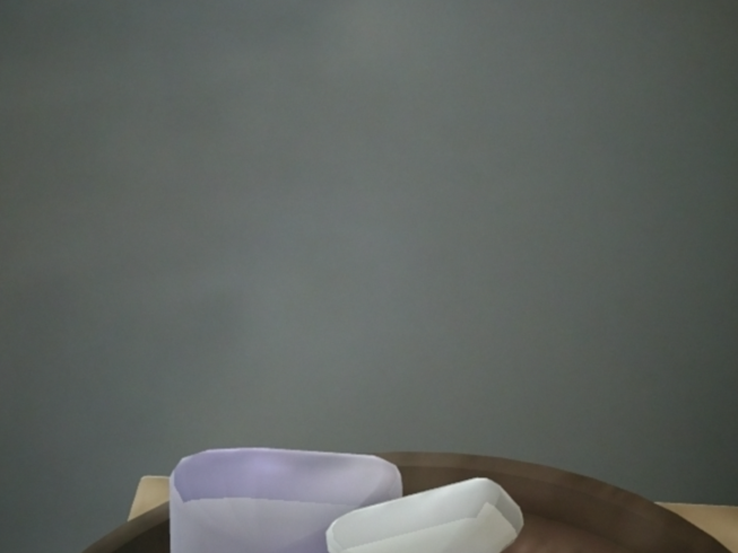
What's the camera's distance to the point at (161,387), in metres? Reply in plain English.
The point at (161,387) sits about 2.50 metres away.
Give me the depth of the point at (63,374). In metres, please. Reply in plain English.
2.52 metres, roughly.
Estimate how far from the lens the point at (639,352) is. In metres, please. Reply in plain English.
Close to 2.49 metres.
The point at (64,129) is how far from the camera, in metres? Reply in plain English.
Depth: 2.74 metres.
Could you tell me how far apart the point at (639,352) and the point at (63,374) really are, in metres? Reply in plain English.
The distance is about 0.39 metres.
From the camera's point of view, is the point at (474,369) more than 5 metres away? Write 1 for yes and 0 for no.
0
